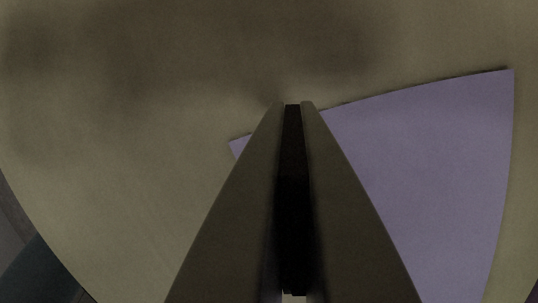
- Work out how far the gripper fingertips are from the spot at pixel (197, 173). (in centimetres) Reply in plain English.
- Measured at the fingertips, my distance to the spot at pixel (197, 173) is 10.0 centimetres.
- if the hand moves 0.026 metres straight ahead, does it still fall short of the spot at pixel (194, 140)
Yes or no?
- Yes.
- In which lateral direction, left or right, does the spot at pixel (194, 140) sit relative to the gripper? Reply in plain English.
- With the gripper as reference, the spot at pixel (194, 140) sits to the left.
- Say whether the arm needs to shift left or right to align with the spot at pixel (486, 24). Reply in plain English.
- The spot at pixel (486, 24) is positioned to the gripper's right.
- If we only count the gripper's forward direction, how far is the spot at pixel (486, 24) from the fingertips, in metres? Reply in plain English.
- Along the gripper's pointing direction, the spot at pixel (486, 24) lies ahead of the fingertips by 0.065 metres.
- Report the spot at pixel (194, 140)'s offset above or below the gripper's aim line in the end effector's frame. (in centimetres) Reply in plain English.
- The TCP, moving up or down in the gripper's own frame to center on the spot at pixel (194, 140), needs to go 2.0 centimetres down.
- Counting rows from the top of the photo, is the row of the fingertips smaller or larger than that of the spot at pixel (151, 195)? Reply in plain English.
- The row number is smaller for the fingertips.
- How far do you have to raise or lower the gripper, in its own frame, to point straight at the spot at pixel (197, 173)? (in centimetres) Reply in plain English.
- In the gripper frame, the vertical correction needed to align with the spot at pixel (197, 173) is 4.3 centimetres down.
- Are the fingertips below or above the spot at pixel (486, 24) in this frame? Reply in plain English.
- In the frame, the fingertips are below the spot at pixel (486, 24).
